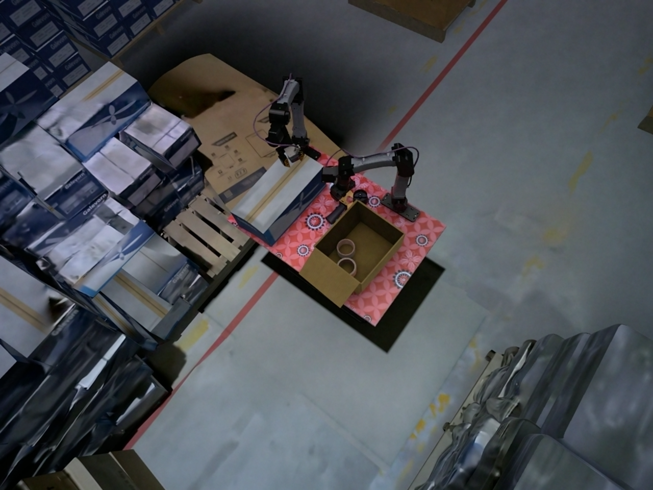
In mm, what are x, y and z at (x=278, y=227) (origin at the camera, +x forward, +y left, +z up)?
(1936, 227, 84)

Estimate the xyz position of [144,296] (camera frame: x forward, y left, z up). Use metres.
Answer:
(2.402, 1.076, -0.306)

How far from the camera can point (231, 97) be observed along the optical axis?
313.5 cm

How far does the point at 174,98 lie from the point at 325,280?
2205mm

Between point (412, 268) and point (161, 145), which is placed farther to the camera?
point (161, 145)

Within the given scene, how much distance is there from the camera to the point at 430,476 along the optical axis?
207.1cm

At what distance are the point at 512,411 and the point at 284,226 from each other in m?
1.281

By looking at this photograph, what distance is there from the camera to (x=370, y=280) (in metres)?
1.804

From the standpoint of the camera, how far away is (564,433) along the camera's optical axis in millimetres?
1283

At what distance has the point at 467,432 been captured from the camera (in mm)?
1921

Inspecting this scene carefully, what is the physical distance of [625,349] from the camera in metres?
1.354

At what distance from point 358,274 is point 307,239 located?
0.313m

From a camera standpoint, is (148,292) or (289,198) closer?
(289,198)

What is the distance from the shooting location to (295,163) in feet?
6.471

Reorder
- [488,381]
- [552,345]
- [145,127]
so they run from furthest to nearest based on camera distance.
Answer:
[145,127] > [488,381] > [552,345]

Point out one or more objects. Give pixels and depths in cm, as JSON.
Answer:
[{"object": "white-topped blue carton", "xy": [147, 132], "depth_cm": 246.5}, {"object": "open brown carton", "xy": [359, 226], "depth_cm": 201.0}]

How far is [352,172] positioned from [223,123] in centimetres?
166.3

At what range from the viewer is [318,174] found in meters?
1.958
